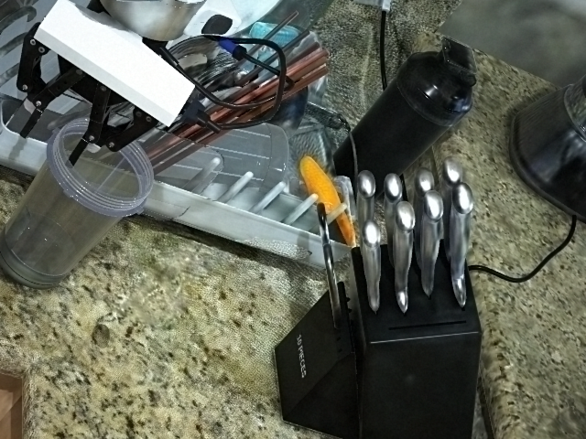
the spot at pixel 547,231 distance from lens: 2.09m
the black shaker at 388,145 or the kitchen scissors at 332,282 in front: the kitchen scissors
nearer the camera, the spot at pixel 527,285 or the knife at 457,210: the knife at 457,210
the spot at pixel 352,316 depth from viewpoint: 1.81m
